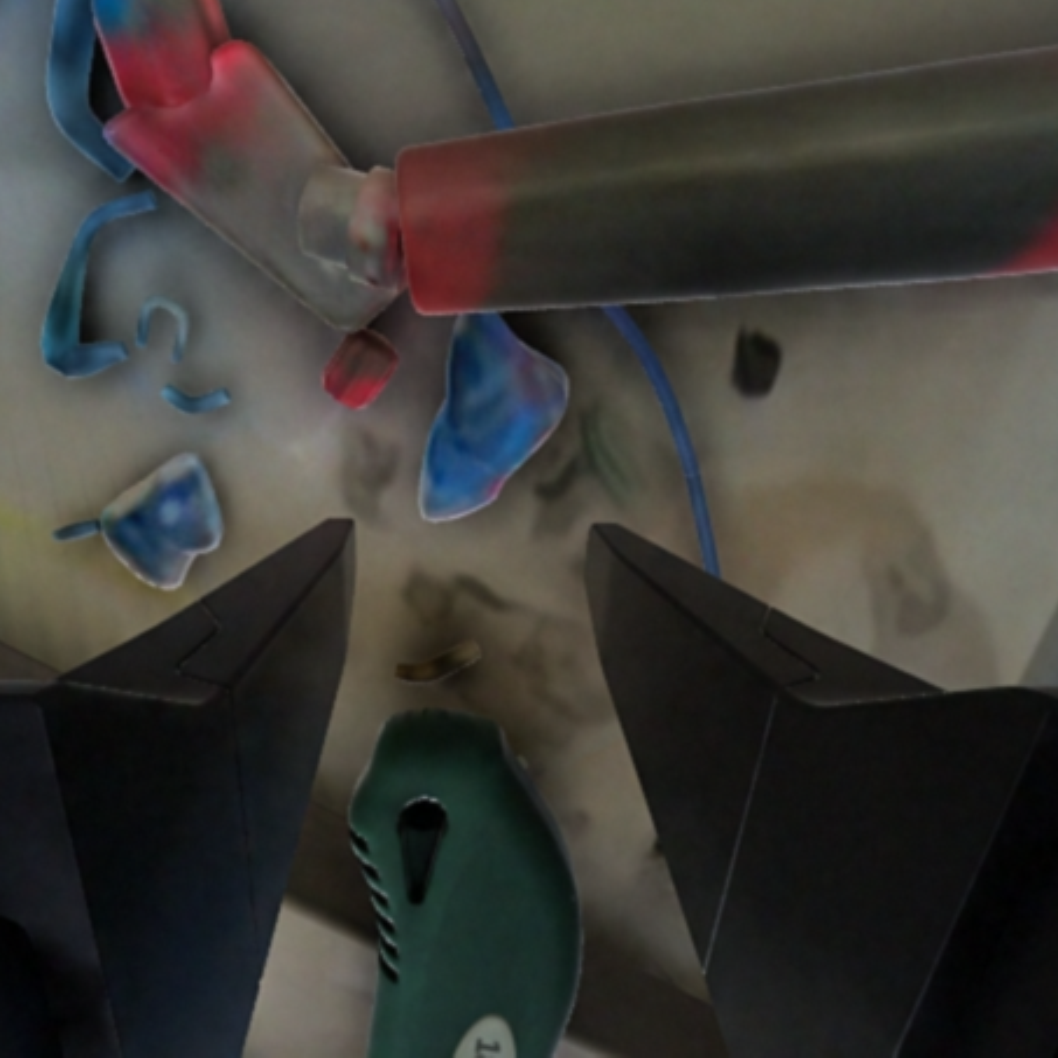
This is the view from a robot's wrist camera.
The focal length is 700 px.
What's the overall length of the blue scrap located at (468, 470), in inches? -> 1.3 inches
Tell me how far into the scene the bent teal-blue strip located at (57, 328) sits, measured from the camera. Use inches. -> 4.9 inches
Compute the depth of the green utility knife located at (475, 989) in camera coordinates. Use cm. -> 12.2 centimetres
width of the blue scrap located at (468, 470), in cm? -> 2.1 centimetres
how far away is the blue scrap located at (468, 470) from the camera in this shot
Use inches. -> 5.1 inches
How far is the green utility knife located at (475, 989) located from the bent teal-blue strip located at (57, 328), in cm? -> 13.8 centimetres
